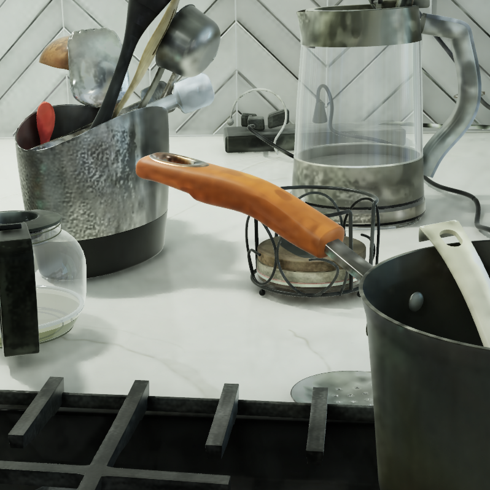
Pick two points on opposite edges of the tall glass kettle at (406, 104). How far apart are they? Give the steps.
Physical size: about 20.9 cm
Endpoints: (296, 101), (478, 106)
Size in the image = sqrt((478 - 296)^2 + (106 - 101)^2) = 182 px
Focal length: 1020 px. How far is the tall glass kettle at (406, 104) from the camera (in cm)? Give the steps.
Depth = focal length * physical size / size in the image = 1020 * 20.9 / 182 = 117.1 cm
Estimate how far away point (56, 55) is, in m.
1.144
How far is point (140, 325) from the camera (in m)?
0.892
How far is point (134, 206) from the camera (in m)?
1.029
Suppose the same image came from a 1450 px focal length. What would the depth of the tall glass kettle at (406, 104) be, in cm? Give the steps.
Depth = focal length * physical size / size in the image = 1450 * 20.9 / 182 = 166.5 cm
